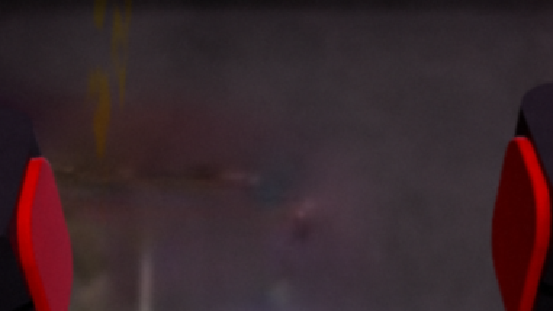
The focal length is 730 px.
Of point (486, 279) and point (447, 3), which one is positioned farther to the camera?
point (447, 3)

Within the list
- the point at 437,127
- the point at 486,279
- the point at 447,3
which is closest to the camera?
the point at 486,279

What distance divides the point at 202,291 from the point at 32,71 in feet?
1.161

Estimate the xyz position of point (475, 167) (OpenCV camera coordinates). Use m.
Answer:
(0.234, 0.015, 0.869)

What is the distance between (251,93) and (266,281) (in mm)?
234

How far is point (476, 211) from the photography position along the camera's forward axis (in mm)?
849

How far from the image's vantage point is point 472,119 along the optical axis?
2.927 ft

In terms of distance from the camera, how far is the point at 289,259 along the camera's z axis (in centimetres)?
82.4

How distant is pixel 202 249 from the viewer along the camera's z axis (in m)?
0.826

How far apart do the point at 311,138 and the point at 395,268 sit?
18.2 centimetres

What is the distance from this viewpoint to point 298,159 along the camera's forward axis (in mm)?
869

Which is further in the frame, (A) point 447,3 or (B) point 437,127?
(A) point 447,3

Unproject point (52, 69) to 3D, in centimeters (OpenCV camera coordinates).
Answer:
(-28.1, -10.9, 90.8)

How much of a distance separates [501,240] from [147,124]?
752mm

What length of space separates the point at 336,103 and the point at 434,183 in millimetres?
152

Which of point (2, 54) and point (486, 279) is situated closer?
point (486, 279)

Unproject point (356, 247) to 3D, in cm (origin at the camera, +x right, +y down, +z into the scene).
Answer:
(9.0, 10.5, 83.0)

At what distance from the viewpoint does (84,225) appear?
833mm

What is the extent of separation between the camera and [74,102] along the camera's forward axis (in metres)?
0.891

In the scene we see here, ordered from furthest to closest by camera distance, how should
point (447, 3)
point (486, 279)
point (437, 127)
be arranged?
point (447, 3), point (437, 127), point (486, 279)

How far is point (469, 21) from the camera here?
0.944m

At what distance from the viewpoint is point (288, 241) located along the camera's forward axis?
0.831 metres

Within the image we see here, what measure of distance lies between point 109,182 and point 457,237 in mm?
409
